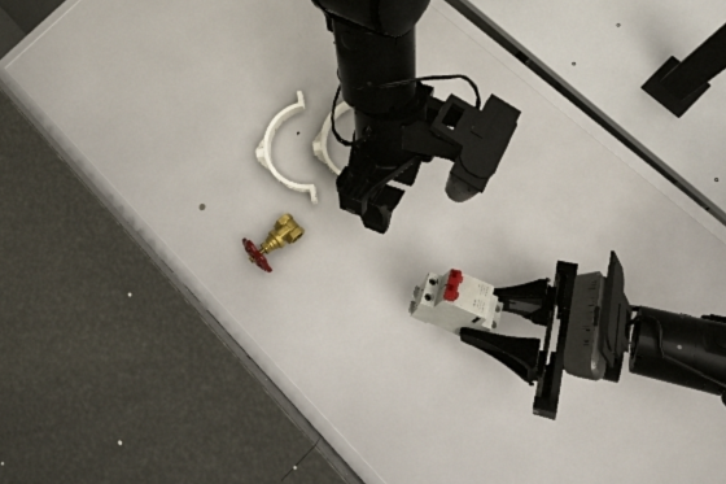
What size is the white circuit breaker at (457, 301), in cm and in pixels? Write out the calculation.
True size ≈ 8.6 cm
Endpoints: (416, 286), (500, 318)
Size in pixels = √((500 − 416)² + (318 − 286)²) = 90 px
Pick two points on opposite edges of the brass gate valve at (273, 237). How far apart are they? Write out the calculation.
True size ≈ 7.2 cm
Endpoints: (250, 261), (292, 219)
Size in pixels = √((292 − 250)² + (261 − 219)²) = 59 px
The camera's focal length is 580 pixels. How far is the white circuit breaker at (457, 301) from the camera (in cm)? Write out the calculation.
Depth = focal length × true size ÷ size in pixels = 580 × 8.6 ÷ 90 = 55.4 cm
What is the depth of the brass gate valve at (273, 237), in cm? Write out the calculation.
Depth = focal length × true size ÷ size in pixels = 580 × 7.2 ÷ 59 = 70.8 cm
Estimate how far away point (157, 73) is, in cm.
79.6
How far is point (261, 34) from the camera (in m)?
0.793
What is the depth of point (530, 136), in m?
0.725
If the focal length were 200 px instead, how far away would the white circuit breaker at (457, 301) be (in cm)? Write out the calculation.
Depth = focal length × true size ÷ size in pixels = 200 × 8.6 ÷ 90 = 19.1 cm
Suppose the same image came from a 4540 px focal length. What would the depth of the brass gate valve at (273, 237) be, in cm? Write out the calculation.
Depth = focal length × true size ÷ size in pixels = 4540 × 7.2 ÷ 59 = 554.0 cm
